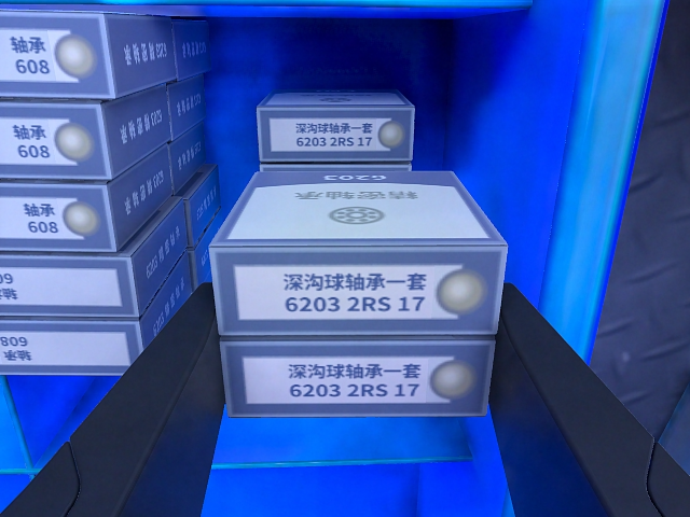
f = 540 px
Distance of the small grey box at (344, 254) relative to the spot at pixel (602, 324)?
approx 0.198 m
From where this photo was taken, how far away is the small grey box at (344, 254)?
About 0.081 m from the camera.
depth from camera for the spot at pixel (204, 249)
Approximately 0.182 m.
Between the spot at pixel (159, 37) and the spot at pixel (51, 51), what's closest to the camera?
It looks like the spot at pixel (51, 51) is nearer.
